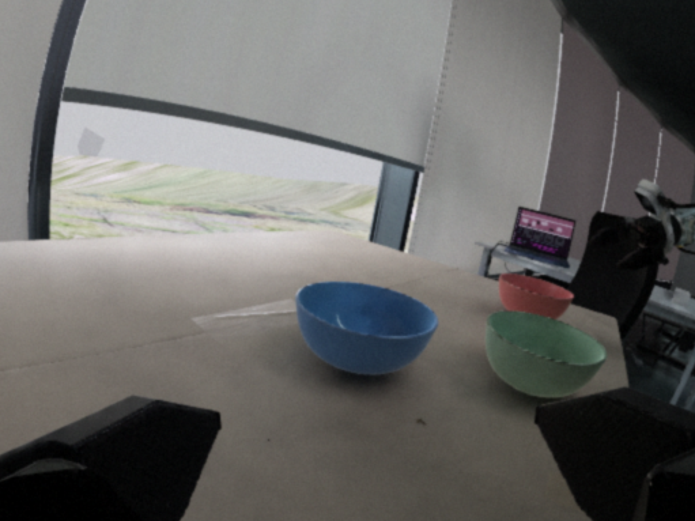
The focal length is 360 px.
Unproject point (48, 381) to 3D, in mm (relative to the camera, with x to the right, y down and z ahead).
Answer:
(-224, 92, 194)

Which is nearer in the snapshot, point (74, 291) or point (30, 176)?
point (74, 291)

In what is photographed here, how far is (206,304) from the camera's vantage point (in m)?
0.402

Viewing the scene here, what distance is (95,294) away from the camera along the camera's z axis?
1.147 ft

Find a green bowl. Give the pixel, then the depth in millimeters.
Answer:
[537,343], 373 millimeters

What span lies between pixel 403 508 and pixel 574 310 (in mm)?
631

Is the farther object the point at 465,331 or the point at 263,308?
the point at 465,331

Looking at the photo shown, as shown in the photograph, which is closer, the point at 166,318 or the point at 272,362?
the point at 272,362

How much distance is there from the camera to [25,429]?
14.5 centimetres

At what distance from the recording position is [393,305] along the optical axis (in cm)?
38.4

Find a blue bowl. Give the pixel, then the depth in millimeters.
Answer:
(367,346), 269 millimeters

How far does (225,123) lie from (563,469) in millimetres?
993

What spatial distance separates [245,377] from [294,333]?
4.01 inches

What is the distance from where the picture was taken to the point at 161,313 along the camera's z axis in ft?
1.152

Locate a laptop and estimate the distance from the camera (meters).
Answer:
(555, 261), 1.571 meters

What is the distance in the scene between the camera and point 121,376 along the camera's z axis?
9.21 inches

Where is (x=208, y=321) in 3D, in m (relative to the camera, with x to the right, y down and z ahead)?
(-0.147, 0.065, 0.360)

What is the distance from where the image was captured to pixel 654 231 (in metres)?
0.389

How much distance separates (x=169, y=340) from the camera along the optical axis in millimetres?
305

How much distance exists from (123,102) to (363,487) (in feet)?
2.792
